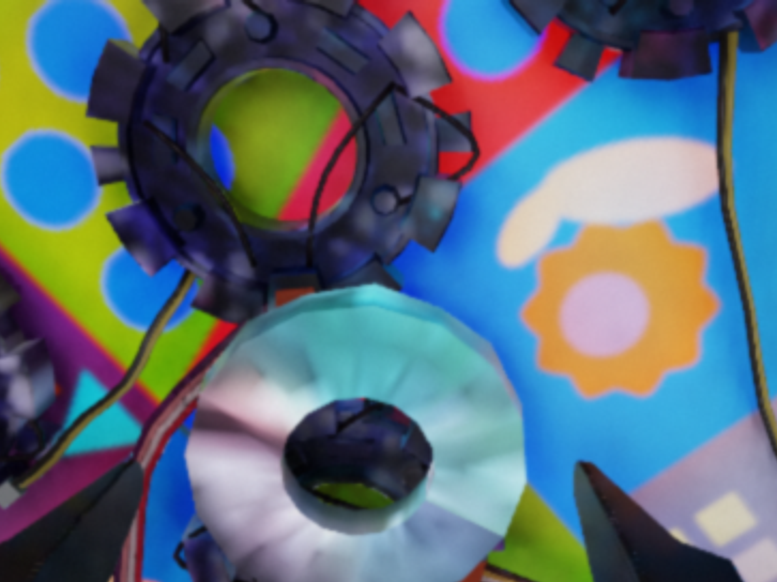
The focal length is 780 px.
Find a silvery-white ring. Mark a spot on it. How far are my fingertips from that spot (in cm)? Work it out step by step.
Where the fingertips would meet: at (359, 462), depth ≈ 13.8 cm
Silvery-white ring: at (255, 388), depth ≈ 13.2 cm
Ahead = object depth - fingertip depth = 13.2 - 13.8 = -0.6 cm
Right of the fingertips ≈ -1.7 cm
Down from the fingertips ≈ -1.4 cm
Straight-line distance = sqrt(ahead^2 + right^2 + down^2) = sqrt((-0.6)^2 + (-1.7)^2 + (-1.4)^2) = 2.3 cm
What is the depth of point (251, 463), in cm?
13.6
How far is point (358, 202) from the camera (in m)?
0.139
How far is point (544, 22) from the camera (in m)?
0.125
